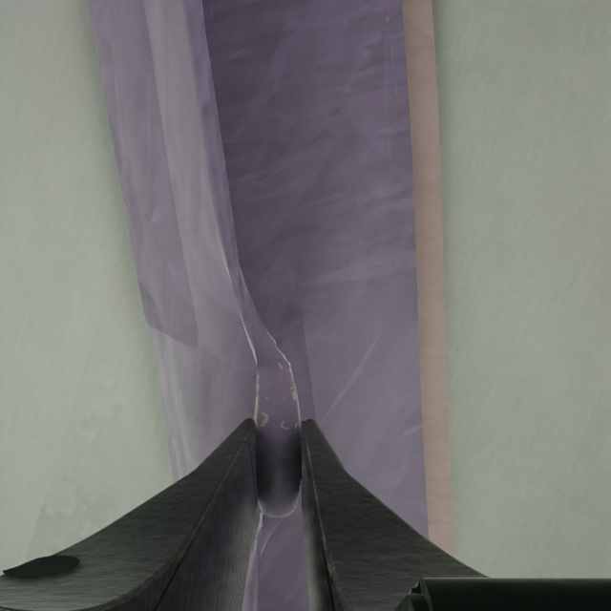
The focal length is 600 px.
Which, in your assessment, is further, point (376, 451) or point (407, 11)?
point (376, 451)

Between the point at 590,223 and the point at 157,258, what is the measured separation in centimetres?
17.9

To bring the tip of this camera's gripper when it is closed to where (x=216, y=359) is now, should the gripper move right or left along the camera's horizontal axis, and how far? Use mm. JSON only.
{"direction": "left", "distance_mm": 20}

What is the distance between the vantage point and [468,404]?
0.270m

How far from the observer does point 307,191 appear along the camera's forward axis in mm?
245

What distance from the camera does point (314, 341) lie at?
0.259 m

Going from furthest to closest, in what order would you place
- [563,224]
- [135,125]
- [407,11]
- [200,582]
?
[563,224] > [407,11] > [135,125] > [200,582]

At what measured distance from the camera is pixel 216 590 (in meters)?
0.085

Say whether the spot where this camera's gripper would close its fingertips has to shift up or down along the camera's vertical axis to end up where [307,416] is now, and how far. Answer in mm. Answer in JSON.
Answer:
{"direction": "down", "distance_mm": 27}

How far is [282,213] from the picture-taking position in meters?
0.245

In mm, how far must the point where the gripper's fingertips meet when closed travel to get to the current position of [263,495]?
18

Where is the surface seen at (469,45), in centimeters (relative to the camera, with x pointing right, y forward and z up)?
(6.5, 23.8, 10.4)

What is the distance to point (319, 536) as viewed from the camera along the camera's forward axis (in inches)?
2.78

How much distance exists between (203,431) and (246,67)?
0.140 m

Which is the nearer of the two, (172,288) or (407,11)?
(172,288)

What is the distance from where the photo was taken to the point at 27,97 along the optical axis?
24.5 cm

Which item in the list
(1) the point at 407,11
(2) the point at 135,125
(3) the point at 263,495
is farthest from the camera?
(1) the point at 407,11

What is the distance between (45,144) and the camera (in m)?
0.249

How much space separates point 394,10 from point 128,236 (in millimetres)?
141

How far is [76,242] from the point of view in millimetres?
258

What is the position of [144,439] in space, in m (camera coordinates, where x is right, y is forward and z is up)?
(-0.075, 0.276, -0.062)

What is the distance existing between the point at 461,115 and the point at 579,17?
58 mm

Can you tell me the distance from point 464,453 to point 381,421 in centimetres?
4.3

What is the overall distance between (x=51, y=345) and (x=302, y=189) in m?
0.132

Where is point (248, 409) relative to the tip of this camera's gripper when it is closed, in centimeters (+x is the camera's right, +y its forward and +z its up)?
(-0.9, 2.8, -0.5)

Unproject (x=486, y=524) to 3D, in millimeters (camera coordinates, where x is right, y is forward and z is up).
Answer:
(86, 282, -104)
